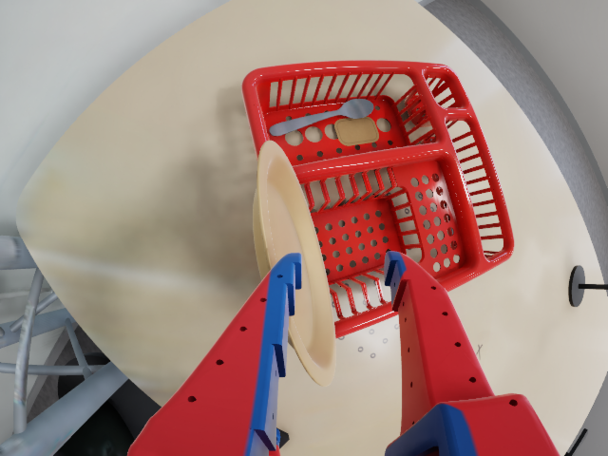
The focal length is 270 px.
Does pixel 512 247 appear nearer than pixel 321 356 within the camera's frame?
No

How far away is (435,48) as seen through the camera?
0.38 meters

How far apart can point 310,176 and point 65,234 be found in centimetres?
31.1

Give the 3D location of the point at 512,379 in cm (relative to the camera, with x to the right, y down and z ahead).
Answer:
(38.7, 28.1, 34.2)

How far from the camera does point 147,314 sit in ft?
0.85

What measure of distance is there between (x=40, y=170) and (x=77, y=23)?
0.21 m

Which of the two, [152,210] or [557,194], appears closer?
[152,210]

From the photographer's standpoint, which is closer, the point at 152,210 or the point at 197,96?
the point at 152,210

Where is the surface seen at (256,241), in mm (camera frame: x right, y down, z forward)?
(-23, 7, 128)

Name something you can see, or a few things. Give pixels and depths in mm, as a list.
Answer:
- spoon (362,105): 324 mm
- red dish rack (436,158): 276 mm

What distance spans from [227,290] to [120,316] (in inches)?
5.45

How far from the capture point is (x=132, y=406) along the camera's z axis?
424 millimetres

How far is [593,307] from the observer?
42.5 centimetres

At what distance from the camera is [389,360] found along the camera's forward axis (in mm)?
304

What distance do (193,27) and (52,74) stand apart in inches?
8.80

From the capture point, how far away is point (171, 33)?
0.36m

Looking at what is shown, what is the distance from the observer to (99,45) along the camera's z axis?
0.840ft

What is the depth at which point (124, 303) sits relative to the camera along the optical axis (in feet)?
0.84
